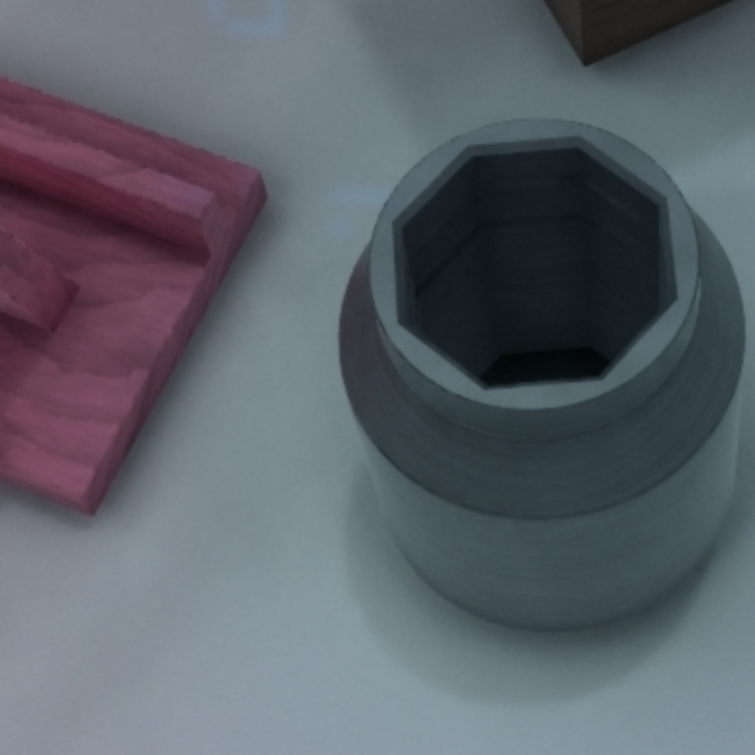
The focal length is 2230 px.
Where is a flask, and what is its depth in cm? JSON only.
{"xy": [555, 276], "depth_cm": 30.4}
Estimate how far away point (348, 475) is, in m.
0.325
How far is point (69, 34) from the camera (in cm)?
35.9
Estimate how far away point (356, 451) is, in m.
0.327
